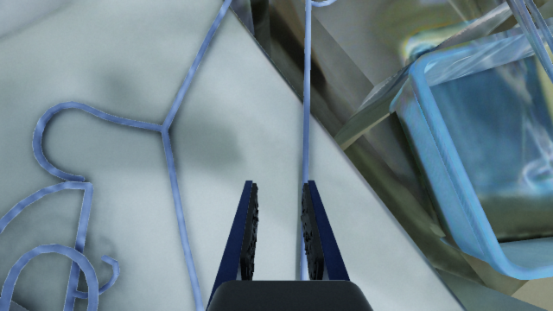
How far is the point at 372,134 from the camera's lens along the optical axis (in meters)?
0.29

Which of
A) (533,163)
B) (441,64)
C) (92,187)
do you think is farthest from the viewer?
(533,163)

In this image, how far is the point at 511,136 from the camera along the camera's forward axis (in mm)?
287

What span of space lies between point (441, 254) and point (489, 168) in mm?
117

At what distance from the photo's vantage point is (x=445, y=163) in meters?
0.23

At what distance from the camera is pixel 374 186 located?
0.36 meters

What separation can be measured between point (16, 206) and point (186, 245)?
0.13 m

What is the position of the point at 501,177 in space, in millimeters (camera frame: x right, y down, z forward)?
(255, 25, 278)

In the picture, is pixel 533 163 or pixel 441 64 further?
pixel 533 163

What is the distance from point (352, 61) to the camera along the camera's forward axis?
0.25m

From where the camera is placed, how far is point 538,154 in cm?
28.2

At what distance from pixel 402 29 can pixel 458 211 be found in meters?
0.19

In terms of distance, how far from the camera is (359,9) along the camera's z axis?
259mm

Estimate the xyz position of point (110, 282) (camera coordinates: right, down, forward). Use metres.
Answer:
(-0.116, 0.089, 0.171)

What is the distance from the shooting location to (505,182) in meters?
0.28

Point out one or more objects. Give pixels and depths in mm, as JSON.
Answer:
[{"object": "light blue basket", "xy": [505, 47], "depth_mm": 262}, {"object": "blue hanger", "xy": [190, 269], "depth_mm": 184}]

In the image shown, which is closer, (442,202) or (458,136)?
(442,202)

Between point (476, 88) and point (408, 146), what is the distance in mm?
116
